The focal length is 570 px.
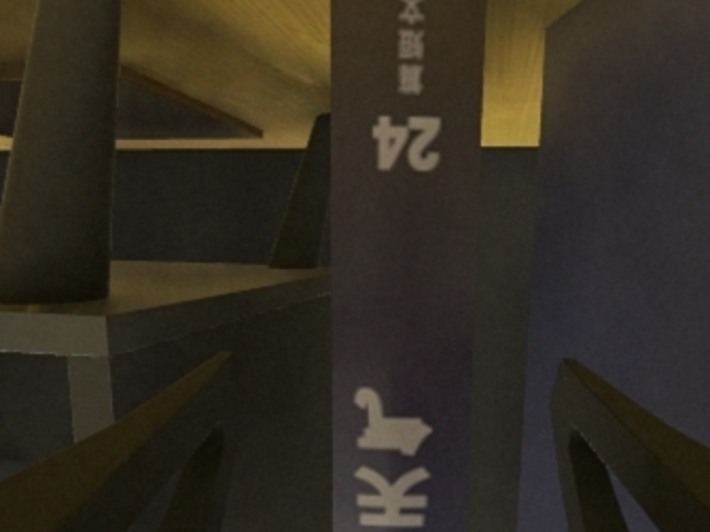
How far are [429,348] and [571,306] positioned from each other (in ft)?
0.387

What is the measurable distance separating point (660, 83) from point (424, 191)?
10.1cm

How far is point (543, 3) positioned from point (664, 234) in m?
0.116

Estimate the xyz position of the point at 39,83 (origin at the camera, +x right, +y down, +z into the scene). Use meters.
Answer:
(-0.103, -0.058, 0.210)

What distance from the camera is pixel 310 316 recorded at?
0.368 meters

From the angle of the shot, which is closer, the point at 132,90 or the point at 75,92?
the point at 75,92

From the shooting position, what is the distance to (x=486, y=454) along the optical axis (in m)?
0.608

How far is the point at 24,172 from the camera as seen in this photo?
21.3 cm

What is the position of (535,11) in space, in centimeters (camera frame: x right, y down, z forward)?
(7.7, -10.4, 24.8)

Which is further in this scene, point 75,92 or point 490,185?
point 490,185

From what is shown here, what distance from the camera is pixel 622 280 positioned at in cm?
19.6

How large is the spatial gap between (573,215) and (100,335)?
0.182 meters

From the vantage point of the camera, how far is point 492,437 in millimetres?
606

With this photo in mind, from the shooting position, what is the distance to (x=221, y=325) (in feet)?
0.847

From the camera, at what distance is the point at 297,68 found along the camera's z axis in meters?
0.349

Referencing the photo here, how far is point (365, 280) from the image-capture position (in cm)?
13.9

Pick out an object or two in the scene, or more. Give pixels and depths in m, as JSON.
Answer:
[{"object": "dark book", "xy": [416, 388], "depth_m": 0.138}]

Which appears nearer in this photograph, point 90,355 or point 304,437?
point 90,355
